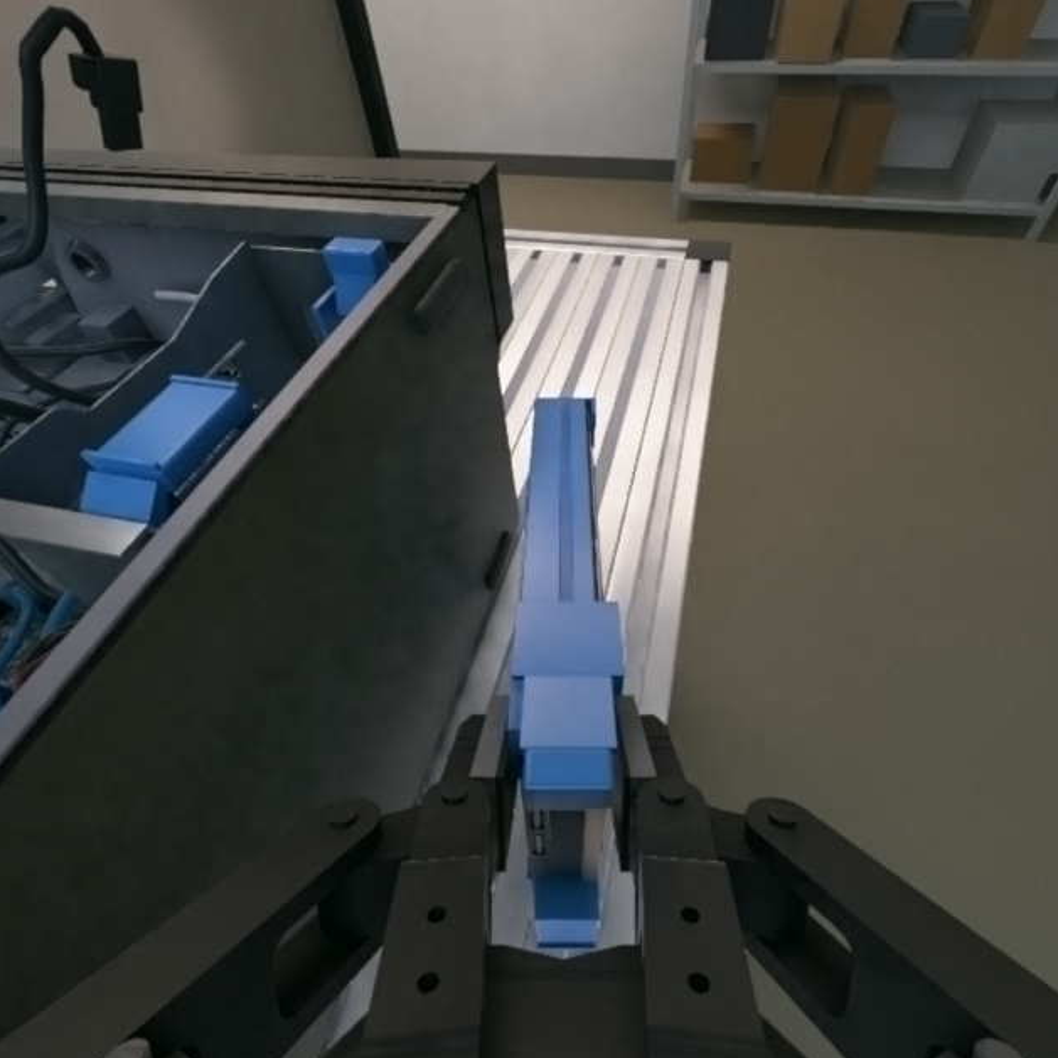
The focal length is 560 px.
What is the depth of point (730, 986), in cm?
6.3
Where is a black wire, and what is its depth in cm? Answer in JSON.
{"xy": [7, 261], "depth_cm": 15.6}
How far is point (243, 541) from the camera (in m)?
0.115
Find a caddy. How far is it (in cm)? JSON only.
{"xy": [149, 462], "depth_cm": 11.1}
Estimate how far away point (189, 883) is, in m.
0.115
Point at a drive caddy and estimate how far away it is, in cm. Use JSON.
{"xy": [573, 779], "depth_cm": 10.5}
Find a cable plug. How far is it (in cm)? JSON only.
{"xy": [117, 106], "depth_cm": 15.9}
